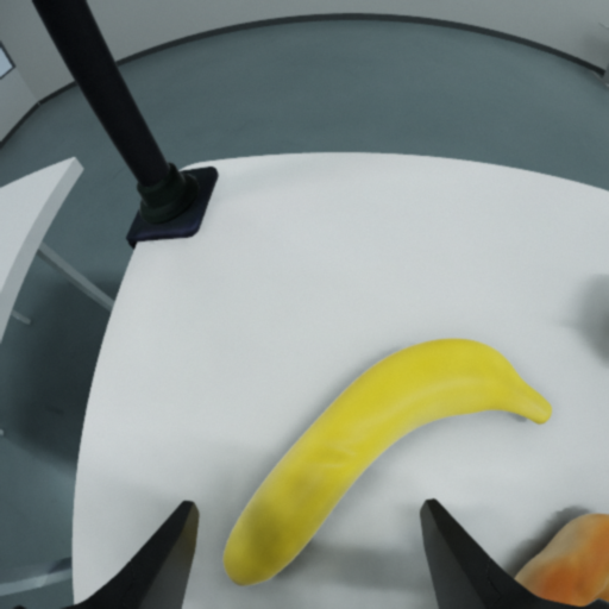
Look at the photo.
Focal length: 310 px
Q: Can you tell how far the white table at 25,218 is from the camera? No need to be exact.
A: About 28 centimeters.
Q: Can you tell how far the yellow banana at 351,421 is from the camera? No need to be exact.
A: About 12 centimeters.
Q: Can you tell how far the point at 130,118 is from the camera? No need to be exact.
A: About 15 centimeters.
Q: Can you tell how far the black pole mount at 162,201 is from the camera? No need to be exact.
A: About 21 centimeters.
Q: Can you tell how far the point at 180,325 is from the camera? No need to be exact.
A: About 19 centimeters.
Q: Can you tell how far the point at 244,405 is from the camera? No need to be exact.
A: About 16 centimeters.
